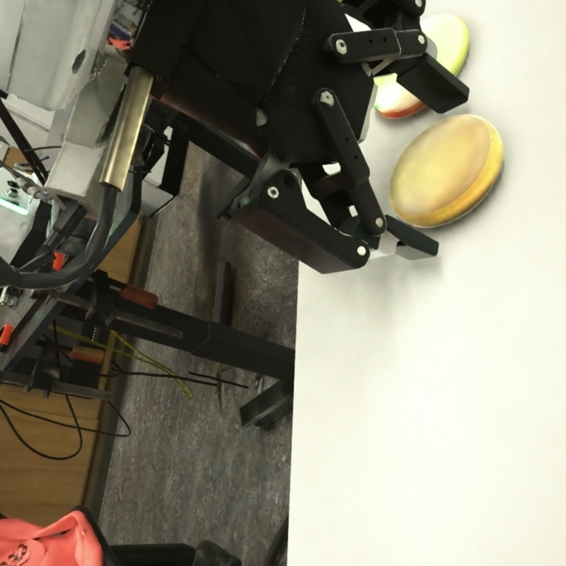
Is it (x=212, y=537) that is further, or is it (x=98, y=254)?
(x=212, y=537)

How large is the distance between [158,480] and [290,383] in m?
0.857

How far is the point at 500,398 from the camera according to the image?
0.621 ft

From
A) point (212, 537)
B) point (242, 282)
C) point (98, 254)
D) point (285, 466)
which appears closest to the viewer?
point (98, 254)

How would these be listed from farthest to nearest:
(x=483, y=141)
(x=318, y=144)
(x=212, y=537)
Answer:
1. (x=212, y=537)
2. (x=483, y=141)
3. (x=318, y=144)

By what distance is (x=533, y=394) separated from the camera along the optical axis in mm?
181

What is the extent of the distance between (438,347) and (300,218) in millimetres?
100

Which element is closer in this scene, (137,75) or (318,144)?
(137,75)

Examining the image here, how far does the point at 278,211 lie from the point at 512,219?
0.394 feet

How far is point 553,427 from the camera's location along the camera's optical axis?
0.172 meters

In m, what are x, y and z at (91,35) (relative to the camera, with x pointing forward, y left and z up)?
(0.111, 0.048, 0.062)

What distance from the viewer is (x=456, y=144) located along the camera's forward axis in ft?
0.752

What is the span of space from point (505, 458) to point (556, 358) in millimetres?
46

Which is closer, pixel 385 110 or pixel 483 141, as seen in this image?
pixel 483 141

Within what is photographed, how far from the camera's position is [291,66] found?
7.26 inches

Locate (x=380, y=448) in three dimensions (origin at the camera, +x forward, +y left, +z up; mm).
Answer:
(222, -49, -83)

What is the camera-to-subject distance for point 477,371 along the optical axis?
20.0 cm

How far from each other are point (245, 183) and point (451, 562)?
5.946ft

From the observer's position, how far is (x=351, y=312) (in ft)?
0.879

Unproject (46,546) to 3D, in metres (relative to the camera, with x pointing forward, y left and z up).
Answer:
(0.624, 0.336, -0.373)

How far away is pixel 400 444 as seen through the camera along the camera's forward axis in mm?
215

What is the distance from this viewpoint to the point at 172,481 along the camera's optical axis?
168.7 centimetres

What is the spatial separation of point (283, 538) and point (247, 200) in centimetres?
124.9
